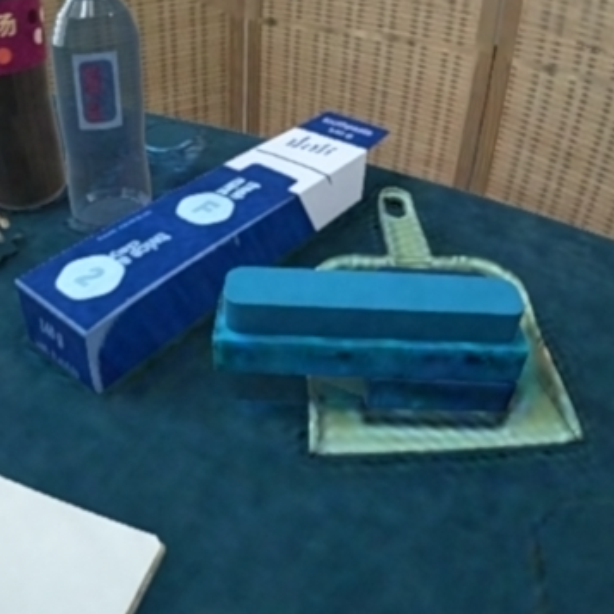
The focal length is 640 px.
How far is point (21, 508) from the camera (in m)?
0.232
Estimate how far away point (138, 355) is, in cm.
30.6
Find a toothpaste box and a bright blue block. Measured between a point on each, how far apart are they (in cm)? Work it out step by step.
Toothpaste box: at (155, 250), depth ≈ 32.1 cm
Bright blue block: at (382, 332), depth ≈ 26.3 cm
Gap in the image plane ≈ 11.0 cm
Depth gap = 32.1 - 26.3 = 5.8 cm
Total distance = √(gap in the image plane² + depth gap²) = √(11.0² + 5.8²) = 12.4 cm
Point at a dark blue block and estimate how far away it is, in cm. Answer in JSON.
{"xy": [470, 391], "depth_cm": 27.5}
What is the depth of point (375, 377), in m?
0.273
